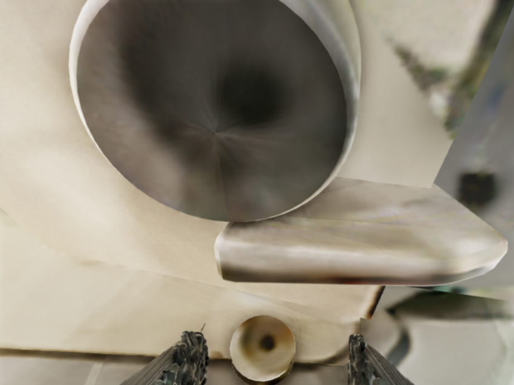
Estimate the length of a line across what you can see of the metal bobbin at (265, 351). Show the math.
Actual span ≈ 2.3 cm
Edges: (230, 351), (295, 351)
Apparent span = 295 - 230 = 65 px
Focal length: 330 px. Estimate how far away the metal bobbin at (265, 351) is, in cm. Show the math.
Depth = focal length × actual span / apparent span = 330 × 2.3 / 65 = 11.7 cm
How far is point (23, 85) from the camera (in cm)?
8.5
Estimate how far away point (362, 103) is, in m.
0.07
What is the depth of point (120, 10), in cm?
4.3
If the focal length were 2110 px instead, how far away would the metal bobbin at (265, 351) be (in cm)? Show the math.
Depth = focal length × actual span / apparent span = 2110 × 2.3 / 65 = 74.7 cm
